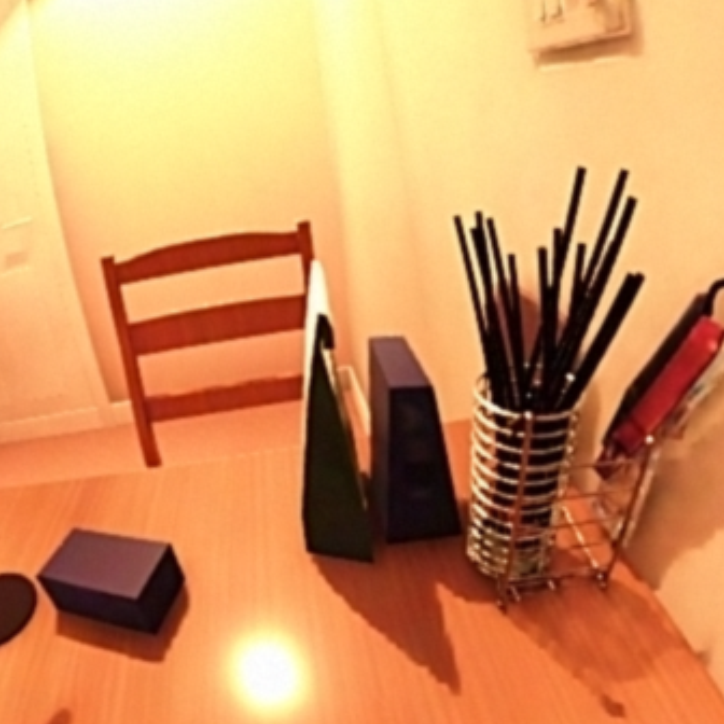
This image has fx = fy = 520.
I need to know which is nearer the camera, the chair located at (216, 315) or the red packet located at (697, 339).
the red packet
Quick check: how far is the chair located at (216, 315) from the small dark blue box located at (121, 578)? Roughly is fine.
~68 cm
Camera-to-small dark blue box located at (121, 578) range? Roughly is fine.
~33 cm
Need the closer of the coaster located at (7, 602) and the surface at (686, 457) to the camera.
the surface at (686, 457)
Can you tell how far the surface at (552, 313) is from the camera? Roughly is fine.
~30 cm
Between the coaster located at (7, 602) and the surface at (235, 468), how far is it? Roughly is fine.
~27 cm
